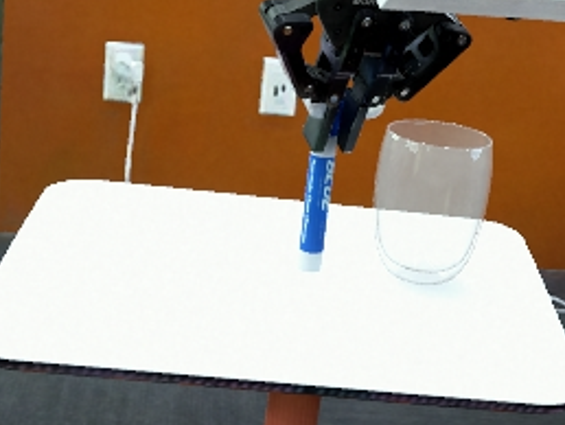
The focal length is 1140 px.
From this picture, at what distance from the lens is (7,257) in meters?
0.849

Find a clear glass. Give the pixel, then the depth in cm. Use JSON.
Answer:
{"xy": [432, 185], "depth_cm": 82.3}

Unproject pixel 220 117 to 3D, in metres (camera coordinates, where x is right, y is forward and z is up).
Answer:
(-0.126, 2.336, 0.194)

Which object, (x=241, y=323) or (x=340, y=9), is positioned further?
(x=241, y=323)

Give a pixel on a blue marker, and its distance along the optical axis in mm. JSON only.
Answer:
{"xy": [314, 202], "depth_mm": 728}

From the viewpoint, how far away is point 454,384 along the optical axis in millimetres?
720

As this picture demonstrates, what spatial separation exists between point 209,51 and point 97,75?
0.737 ft

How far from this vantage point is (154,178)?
7.780ft

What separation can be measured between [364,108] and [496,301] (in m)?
0.239

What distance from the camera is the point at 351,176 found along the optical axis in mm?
2393

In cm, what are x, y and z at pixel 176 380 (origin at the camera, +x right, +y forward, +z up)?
(-6.4, 70.4, -10.1)

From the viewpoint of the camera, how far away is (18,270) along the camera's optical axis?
0.828 meters

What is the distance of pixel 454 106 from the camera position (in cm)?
235.5

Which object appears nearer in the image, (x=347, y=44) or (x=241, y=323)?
(x=347, y=44)

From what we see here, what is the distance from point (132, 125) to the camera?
2302mm

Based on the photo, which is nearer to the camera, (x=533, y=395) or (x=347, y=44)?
(x=347, y=44)

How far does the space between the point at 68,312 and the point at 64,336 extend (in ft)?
0.121

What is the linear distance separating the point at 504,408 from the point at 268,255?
0.263 m

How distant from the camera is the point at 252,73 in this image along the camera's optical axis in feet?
7.578
